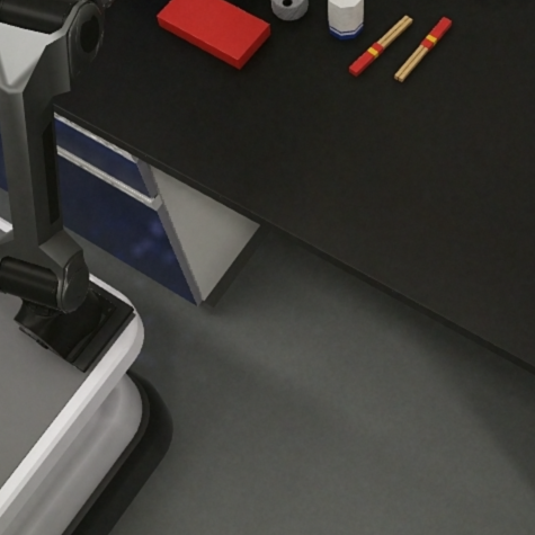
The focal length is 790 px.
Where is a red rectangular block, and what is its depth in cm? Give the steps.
Location: (226, 36)
Edges: (200, 48), (226, 1)
Size in pixels = √((226 - 200)² + (48 - 1)²) = 54 px
Physical size ≈ 8.4 cm
Distance from the camera = focal length × physical size / size in pixels = 790 × 8.4 / 54 = 122.9 cm
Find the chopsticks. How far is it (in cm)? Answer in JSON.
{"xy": [362, 60], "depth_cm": 116.4}
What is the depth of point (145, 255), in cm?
169.2
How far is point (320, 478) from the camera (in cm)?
173.0
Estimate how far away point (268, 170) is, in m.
1.113
